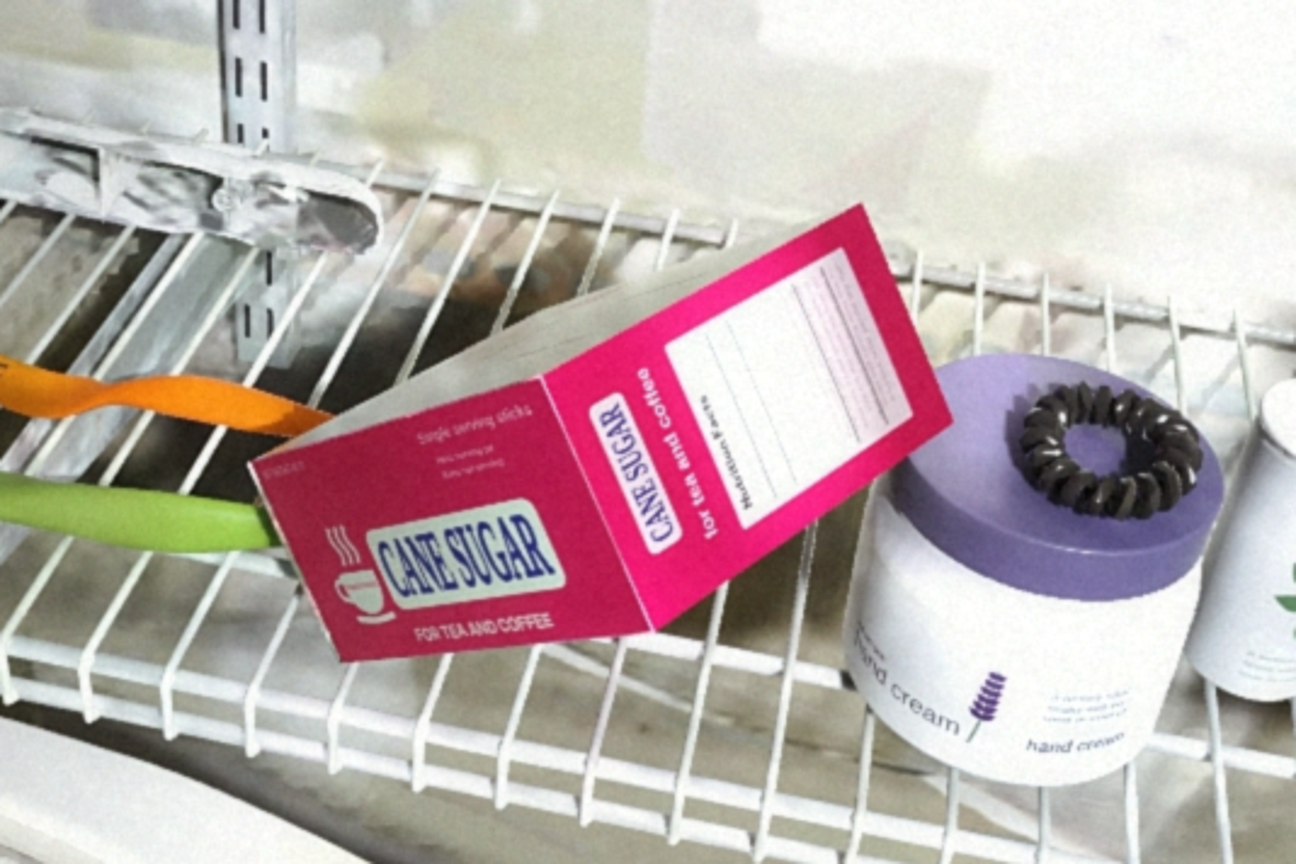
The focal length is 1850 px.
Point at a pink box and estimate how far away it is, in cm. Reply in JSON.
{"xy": [498, 476], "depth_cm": 44.5}
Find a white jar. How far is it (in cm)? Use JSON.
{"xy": [1047, 683], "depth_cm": 49.4}
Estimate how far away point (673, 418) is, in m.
0.438
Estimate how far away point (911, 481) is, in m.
0.501
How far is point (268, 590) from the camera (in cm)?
97.4
